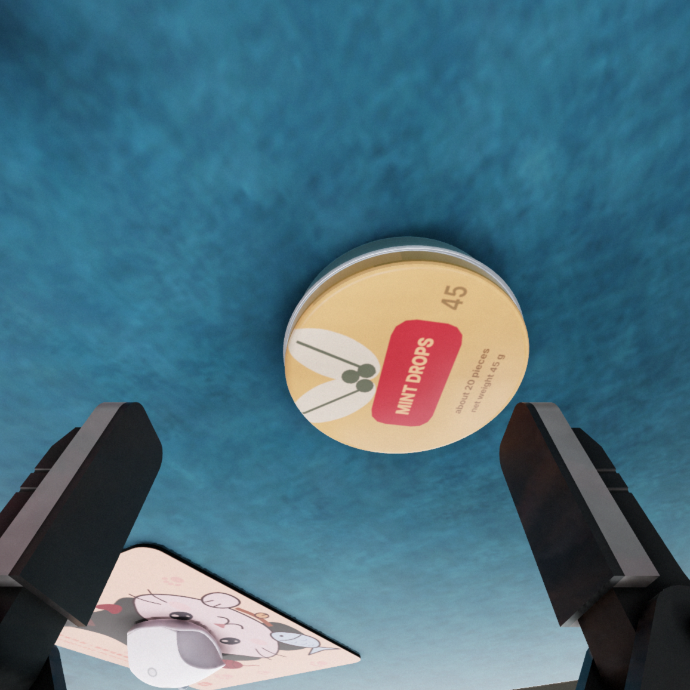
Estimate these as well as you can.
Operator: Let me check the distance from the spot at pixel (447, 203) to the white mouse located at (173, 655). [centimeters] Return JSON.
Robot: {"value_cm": 34.9}
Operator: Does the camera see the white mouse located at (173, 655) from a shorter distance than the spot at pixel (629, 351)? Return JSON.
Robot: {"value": false}
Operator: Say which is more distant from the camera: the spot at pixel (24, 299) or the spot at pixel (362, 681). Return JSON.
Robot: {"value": "spot at pixel (362, 681)"}
